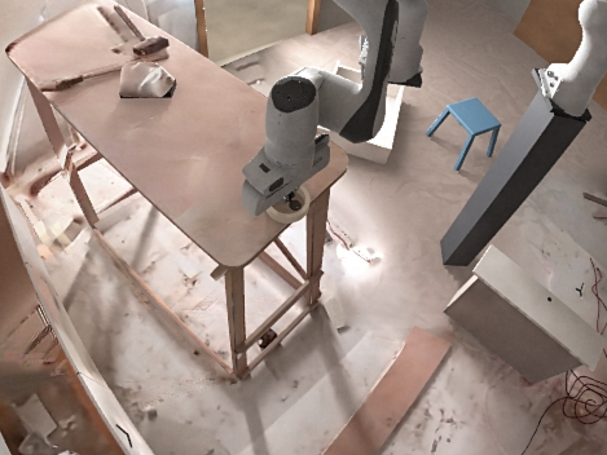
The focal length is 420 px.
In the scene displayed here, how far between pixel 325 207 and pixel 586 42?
0.908m

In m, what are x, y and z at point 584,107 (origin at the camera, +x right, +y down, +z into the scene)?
(0.888, -0.387, 1.079)

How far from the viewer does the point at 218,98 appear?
102.0 centimetres

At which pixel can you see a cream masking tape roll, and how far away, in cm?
(275, 216), 83.6 cm

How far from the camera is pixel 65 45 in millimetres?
1135

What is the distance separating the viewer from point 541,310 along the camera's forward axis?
4.766 feet

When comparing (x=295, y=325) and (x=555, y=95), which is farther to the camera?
(x=295, y=325)

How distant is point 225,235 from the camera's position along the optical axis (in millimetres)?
823

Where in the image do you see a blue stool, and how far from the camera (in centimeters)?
[475, 126], 220.0 centimeters

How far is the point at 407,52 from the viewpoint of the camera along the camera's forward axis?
1.005m

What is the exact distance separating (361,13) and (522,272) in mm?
1362

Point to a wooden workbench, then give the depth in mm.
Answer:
[181,133], 954 mm

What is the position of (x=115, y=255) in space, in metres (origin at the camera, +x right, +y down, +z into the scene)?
(-0.932, 0.136, 1.927)

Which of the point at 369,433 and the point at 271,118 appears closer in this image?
the point at 271,118

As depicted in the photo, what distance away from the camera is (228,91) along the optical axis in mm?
1037

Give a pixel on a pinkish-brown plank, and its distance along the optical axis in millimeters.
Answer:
(392, 401), 1681 millimeters

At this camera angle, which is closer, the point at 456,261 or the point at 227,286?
the point at 227,286

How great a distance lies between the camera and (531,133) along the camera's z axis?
125.1 centimetres

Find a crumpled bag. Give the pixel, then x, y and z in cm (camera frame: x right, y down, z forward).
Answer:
(141, 74), at (-42.3, -39.3, 97.6)

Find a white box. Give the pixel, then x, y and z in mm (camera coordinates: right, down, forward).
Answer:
(505, 328), at (879, 448, 1640)

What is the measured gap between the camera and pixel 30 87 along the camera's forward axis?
49.05 inches

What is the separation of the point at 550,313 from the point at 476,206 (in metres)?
0.559

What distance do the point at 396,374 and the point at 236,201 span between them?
4.120 feet
